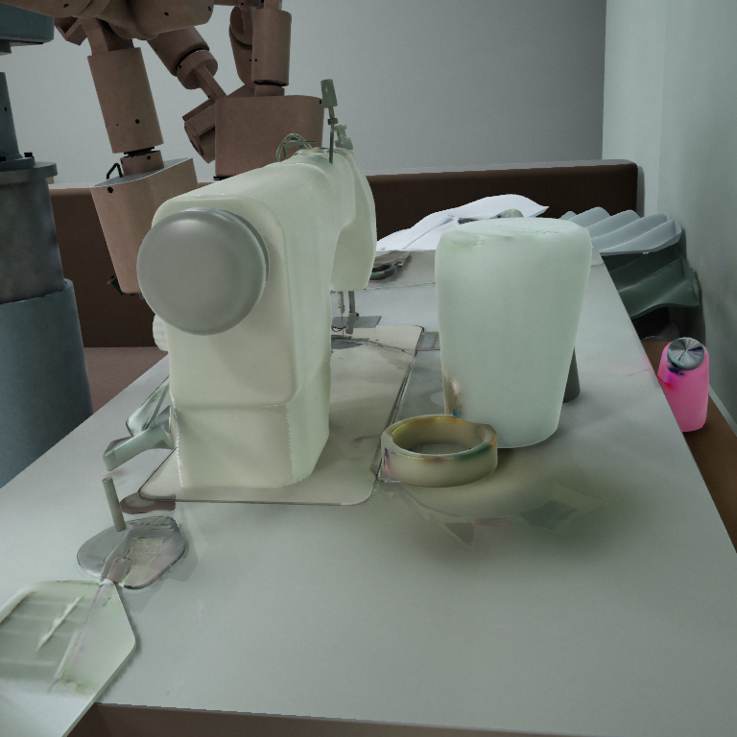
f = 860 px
Which one is more distant from the lens: the cloth at pixel x=653, y=230 or the sewing machine at pixel x=222, y=330?
the cloth
The cloth at pixel x=653, y=230 from the sewing machine at pixel x=222, y=330, distance?
1413 millimeters
If I'm looking through this camera, how far away is point x=696, y=55?
1608 millimeters
How far from the camera would you say the pale tapered cylinder at pixel x=498, y=281 is?
626 millimeters
So how far away from us is point x=23, y=20 in this picture?
1017 millimeters
Is distance camera to the tape roll at pixel x=485, y=450 smaller than 400 millimeters? Return a boolean.
false
